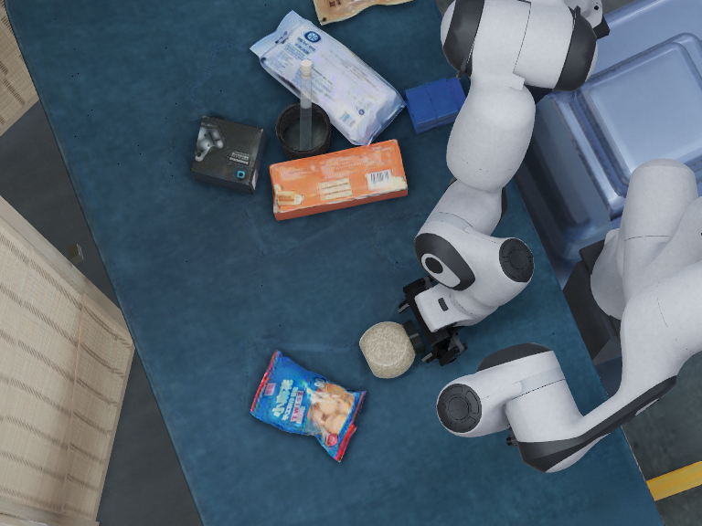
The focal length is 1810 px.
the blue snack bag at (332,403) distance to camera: 2.99 m
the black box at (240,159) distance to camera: 3.03 m
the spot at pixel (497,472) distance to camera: 3.00 m
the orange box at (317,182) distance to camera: 3.04 m
